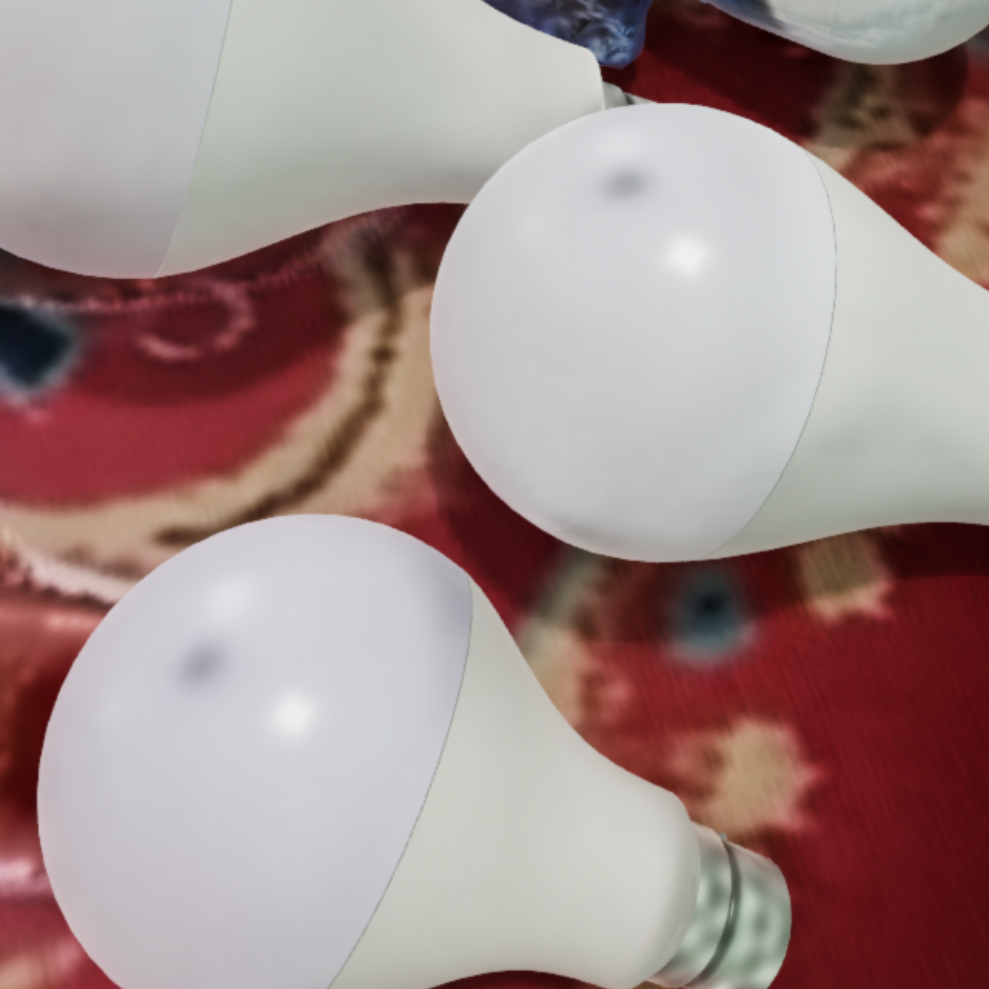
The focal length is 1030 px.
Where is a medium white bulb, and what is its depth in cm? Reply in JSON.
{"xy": [660, 372], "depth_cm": 12.6}
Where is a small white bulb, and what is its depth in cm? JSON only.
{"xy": [244, 763], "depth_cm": 10.3}
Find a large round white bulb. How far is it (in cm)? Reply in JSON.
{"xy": [74, 30], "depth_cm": 12.0}
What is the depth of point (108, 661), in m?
0.11
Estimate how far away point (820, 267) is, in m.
0.13
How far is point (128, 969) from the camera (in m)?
0.11
